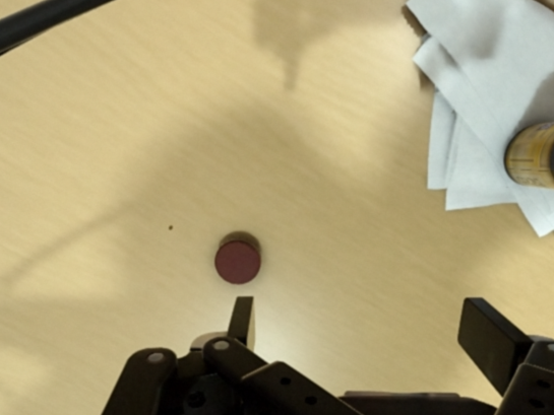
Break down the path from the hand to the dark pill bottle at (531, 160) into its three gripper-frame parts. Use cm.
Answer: right 13.8 / up 5.6 / forward 11.5
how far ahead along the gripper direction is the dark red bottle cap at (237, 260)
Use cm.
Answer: 14.9
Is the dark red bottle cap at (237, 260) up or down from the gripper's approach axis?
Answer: down
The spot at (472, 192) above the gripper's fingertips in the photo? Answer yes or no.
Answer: Yes.
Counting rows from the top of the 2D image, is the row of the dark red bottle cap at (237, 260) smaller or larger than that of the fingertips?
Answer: Smaller.
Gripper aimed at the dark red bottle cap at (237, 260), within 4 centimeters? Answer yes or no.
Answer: No.
